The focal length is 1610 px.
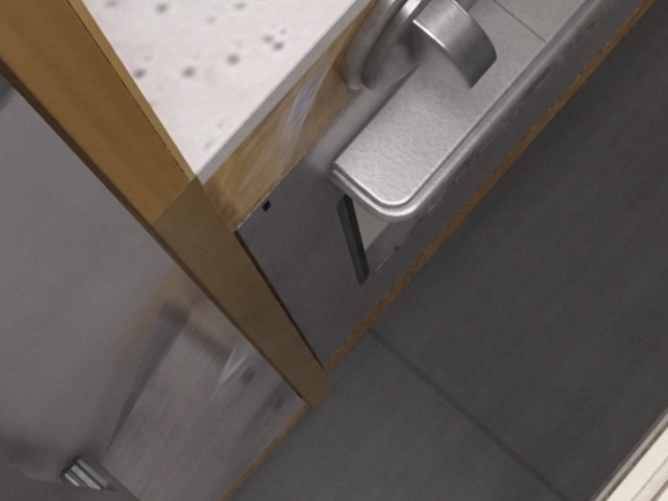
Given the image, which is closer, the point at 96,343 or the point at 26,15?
the point at 26,15

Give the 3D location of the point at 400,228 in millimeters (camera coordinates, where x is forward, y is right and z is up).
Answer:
(788, 32, 11)

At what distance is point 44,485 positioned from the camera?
400 mm

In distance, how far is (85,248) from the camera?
1.207 ft

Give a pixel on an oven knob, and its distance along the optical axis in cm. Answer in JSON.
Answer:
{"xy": [430, 31], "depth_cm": 44.2}

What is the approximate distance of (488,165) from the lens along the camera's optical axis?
2.794 ft

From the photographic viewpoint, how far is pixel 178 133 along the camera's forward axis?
0.401 m

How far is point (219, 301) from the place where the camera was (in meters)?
0.524

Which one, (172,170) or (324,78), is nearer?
(172,170)

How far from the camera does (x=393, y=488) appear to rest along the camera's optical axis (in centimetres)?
93.7

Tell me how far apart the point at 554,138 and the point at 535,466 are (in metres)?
0.196

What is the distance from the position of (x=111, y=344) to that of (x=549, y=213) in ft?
1.797

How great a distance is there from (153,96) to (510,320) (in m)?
0.572

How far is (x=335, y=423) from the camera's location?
0.945m

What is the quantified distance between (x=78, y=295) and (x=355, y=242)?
311 millimetres

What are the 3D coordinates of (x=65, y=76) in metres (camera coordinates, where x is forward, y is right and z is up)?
(0.287, -0.048, 0.031)

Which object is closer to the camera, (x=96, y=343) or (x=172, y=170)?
(x=172, y=170)

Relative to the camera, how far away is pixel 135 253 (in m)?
0.403
